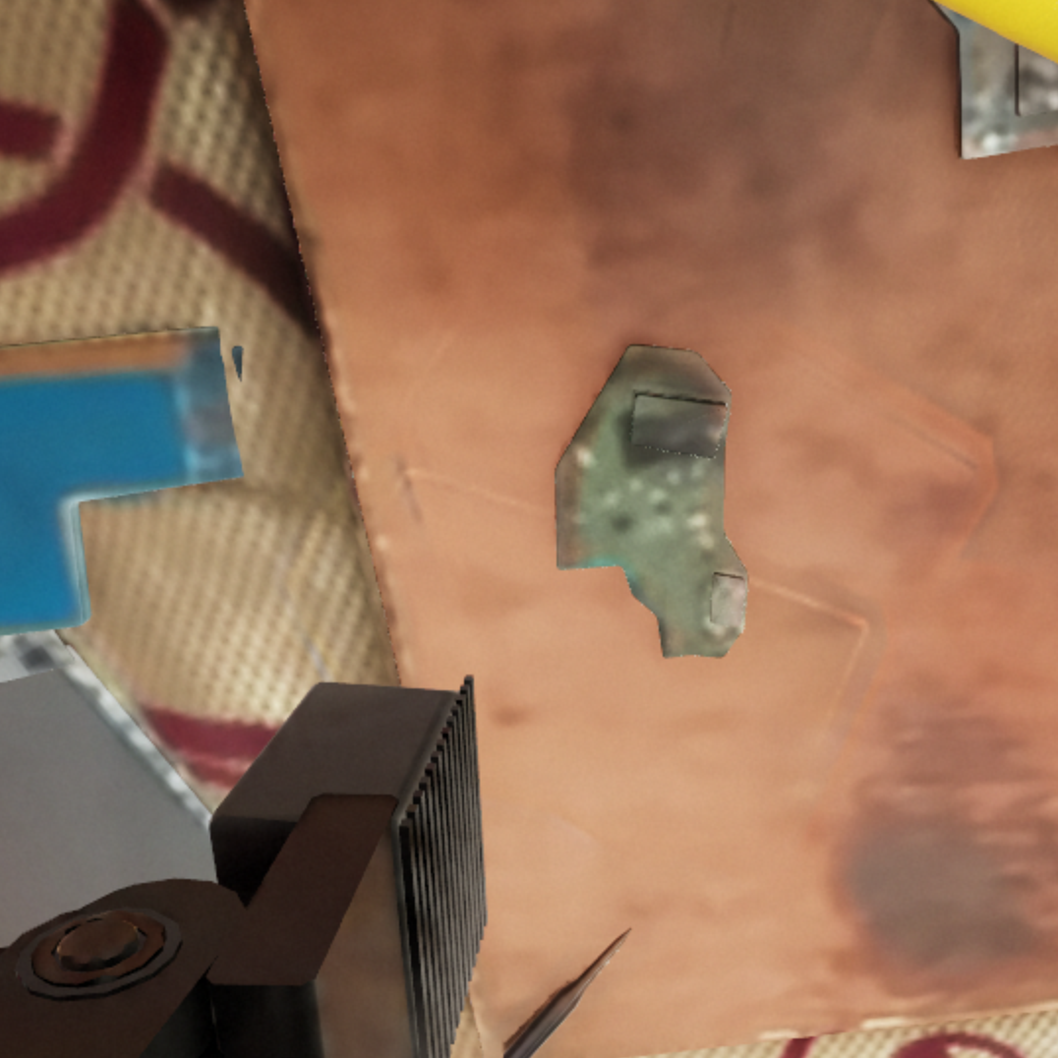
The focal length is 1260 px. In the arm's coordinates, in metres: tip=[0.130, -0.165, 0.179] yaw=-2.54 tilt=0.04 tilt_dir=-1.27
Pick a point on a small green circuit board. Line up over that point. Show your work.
Small green circuit board: at (622, 506)
Going straight down, the gripper lands at: (732, 476)
Offset right in the image: about -0.014 m
Offset up in the image: about -0.003 m
Image right, in the arm's axes = (cos(yaw), sin(yaw)) = (cos(-2.54), sin(-2.54)) = (-0.824, -0.566)
Image up, in the arm's axes = (-sin(yaw), cos(yaw)) = (0.566, -0.824)
Move = offset right * image right + offset up * image up = -0.014 * (-0.824, -0.566) + (-0.003) * (0.566, -0.824) = (0.010, 0.010) m
Goal = tip + move = (0.130, -0.165) + (0.010, 0.010) = (0.140, -0.155) m
Distance to move = sqrt(0.010^2 + 0.010^2) = 0.014 m
Already lined up (within 0.02 m)? 0.014 < 0.02, so yes
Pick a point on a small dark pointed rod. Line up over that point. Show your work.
Small dark pointed rod: at (524, 1053)
Going straight down, the gripper lands at: (732, 476)
Offset right in the image: about -0.031 m
Offset up in the image: about -0.088 m
Image right, in the arm's axes = (cos(yaw), sin(yaw)) = (cos(-2.54), sin(-2.54)) = (-0.824, -0.566)
Image up, in the arm's axes = (-sin(yaw), cos(yaw)) = (0.566, -0.824)
Move = offset right * image right + offset up * image up = -0.031 * (-0.824, -0.566) + (-0.088) * (0.566, -0.824) = (-0.024, 0.090) m
Goal = tip + move = (0.130, -0.165) + (-0.024, 0.090) = (0.106, -0.075) m
Distance to move = sqrt((-0.024)^2 + 0.090^2) = 0.093 m
Already lined up (within 0.02 m)? 0.093 >= 0.02, so no
